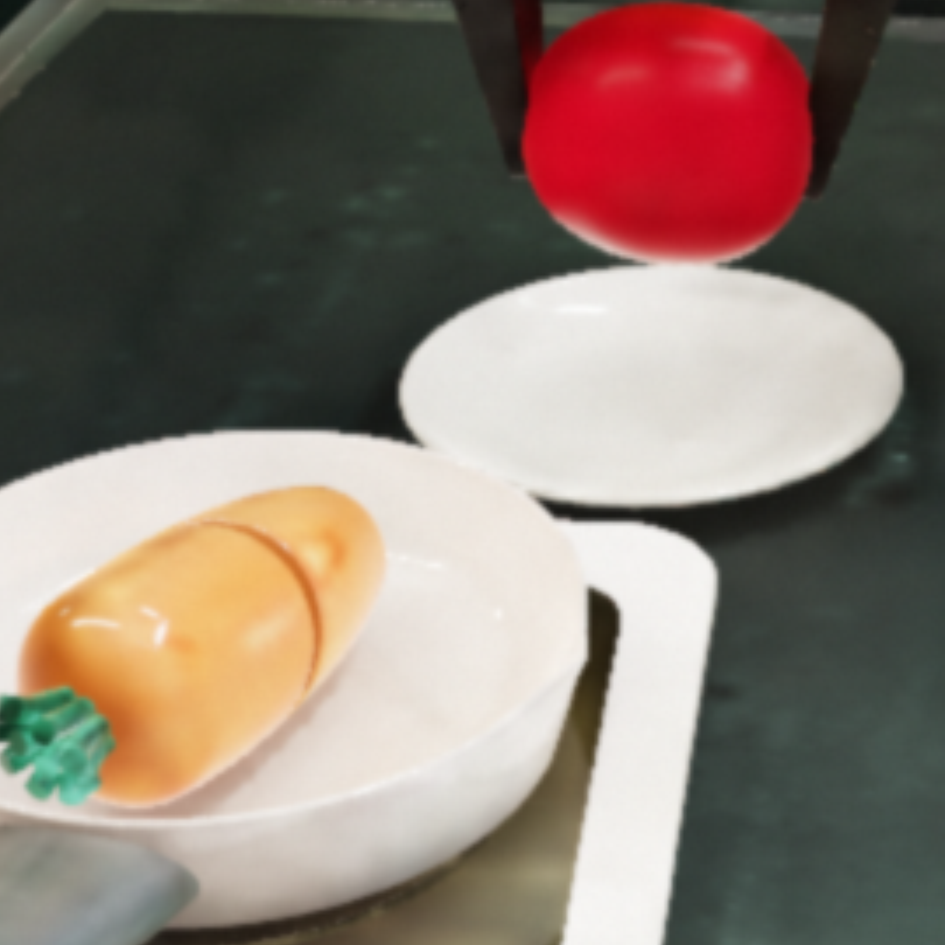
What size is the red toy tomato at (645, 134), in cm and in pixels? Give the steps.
True size ≈ 5.2 cm
Endpoints: (525, 134), (812, 134)
Apparent size = 812 - 525 = 287 px
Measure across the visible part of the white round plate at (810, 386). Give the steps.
True size ≈ 9.9 cm
Endpoints: (399, 386), (903, 386)
Apparent size = 903 - 399 = 504 px
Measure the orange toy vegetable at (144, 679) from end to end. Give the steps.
True size ≈ 5.4 cm
Endpoints: (4, 773), (304, 573)
Apparent size = sqrt((304 - 4)^2 + (773 - 573)^2) = 361 px
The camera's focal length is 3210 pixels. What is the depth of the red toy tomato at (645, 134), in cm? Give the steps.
Depth = focal length * true size / apparent size = 3210 * 5.2 / 287 = 58.2 cm
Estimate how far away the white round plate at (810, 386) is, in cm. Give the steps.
Depth = focal length * true size / apparent size = 3210 * 9.9 / 504 = 63.1 cm
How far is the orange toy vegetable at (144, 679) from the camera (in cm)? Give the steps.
Depth = focal length * true size / apparent size = 3210 * 5.4 / 361 = 48.0 cm
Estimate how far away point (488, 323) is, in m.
0.662
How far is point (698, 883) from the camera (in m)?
0.506
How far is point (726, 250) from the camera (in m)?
0.578
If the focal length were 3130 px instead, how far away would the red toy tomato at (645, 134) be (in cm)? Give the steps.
Depth = focal length * true size / apparent size = 3130 * 5.2 / 287 = 56.7 cm
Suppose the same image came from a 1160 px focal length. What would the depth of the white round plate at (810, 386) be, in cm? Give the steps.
Depth = focal length * true size / apparent size = 1160 * 9.9 / 504 = 22.8 cm
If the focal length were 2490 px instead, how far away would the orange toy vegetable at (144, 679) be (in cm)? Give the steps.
Depth = focal length * true size / apparent size = 2490 * 5.4 / 361 = 37.2 cm
